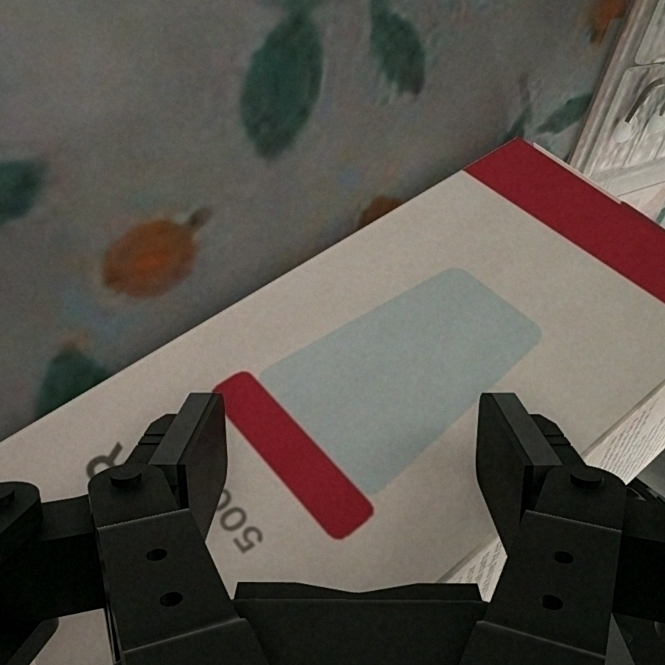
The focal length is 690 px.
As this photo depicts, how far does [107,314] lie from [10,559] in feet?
0.296

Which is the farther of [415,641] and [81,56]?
[81,56]

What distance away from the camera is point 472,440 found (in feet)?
0.541

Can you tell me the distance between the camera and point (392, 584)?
5.65 inches

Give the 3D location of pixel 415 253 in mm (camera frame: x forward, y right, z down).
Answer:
(205, 25, -23)

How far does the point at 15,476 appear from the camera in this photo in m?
0.160

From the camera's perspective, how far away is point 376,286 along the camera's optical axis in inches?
7.73

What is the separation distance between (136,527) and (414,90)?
0.156 meters

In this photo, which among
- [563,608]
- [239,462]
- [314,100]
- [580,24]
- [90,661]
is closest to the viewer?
[563,608]

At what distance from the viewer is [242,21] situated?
15.6 cm

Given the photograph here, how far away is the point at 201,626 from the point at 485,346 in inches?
5.00

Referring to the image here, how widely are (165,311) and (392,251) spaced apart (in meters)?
0.068

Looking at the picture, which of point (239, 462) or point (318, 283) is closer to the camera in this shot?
point (239, 462)

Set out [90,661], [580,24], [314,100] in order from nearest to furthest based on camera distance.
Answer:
1. [90,661]
2. [314,100]
3. [580,24]

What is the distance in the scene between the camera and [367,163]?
208mm

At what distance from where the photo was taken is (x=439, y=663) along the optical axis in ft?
0.242

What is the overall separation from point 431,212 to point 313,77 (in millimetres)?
59

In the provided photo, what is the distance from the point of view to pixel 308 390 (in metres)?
0.175

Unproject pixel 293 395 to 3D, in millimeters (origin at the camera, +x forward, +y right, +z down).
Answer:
(174, -10, 16)

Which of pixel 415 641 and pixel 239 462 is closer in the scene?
pixel 415 641

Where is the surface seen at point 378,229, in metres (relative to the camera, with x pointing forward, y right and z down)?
(0.211, 0.014, -0.031)

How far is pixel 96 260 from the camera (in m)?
0.171
